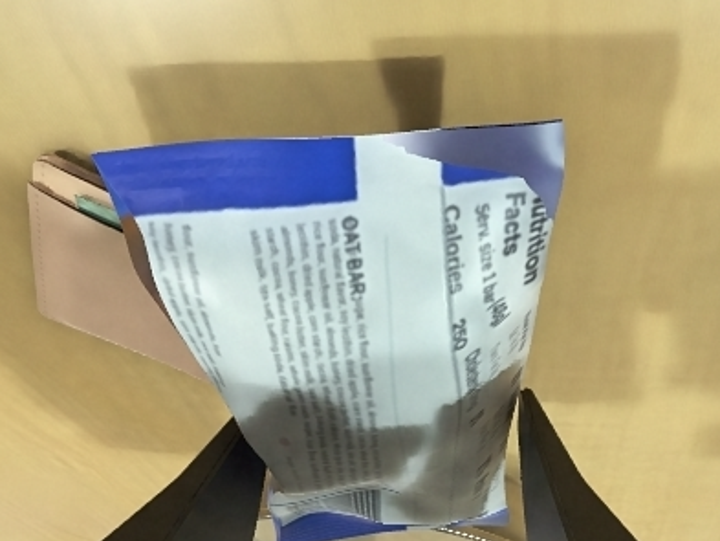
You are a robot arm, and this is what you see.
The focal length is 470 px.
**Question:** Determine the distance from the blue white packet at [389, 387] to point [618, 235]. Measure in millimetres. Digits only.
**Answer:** 84

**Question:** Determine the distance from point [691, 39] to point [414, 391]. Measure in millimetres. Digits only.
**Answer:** 93

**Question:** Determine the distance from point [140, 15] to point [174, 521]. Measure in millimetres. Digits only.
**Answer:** 105

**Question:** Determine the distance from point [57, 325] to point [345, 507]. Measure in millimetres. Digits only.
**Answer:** 140

